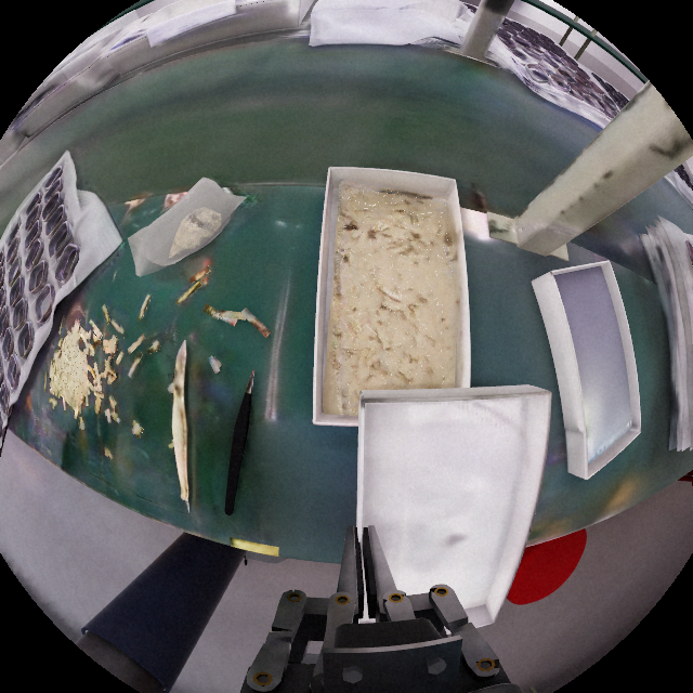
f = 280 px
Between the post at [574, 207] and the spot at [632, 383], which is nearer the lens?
post at [574, 207]
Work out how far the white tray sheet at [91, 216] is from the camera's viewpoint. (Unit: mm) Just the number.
217
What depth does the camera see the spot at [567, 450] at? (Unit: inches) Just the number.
8.2
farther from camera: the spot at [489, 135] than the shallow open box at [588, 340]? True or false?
true
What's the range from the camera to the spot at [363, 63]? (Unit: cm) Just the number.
26.4
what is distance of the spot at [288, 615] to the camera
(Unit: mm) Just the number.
67
